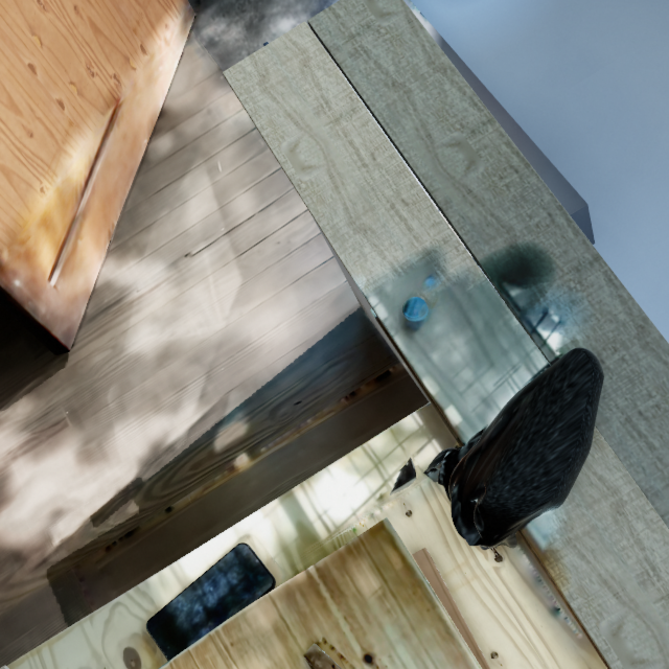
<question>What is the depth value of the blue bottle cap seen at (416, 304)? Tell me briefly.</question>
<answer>Looks like 172 cm.</answer>
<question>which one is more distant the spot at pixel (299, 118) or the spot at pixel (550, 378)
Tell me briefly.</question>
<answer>My answer is the spot at pixel (299, 118).</answer>
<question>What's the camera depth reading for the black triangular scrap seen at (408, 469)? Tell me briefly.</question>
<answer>It's 169 cm away.</answer>
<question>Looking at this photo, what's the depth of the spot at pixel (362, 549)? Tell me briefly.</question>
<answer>159 cm, roughly.</answer>
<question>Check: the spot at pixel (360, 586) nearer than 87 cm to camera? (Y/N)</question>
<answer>N.</answer>
